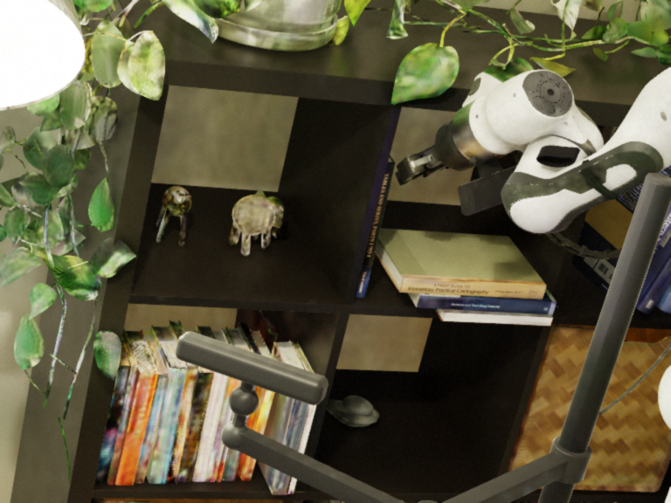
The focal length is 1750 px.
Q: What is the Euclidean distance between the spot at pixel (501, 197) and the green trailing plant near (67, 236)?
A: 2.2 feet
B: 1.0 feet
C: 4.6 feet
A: A
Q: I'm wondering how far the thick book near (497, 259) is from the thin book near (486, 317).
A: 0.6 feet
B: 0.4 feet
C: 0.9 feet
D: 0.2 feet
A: B
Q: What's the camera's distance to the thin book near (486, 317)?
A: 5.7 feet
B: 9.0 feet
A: B
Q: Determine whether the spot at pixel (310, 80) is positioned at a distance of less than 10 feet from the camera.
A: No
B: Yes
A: B
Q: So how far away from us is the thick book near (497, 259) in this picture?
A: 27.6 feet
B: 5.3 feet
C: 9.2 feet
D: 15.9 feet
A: C
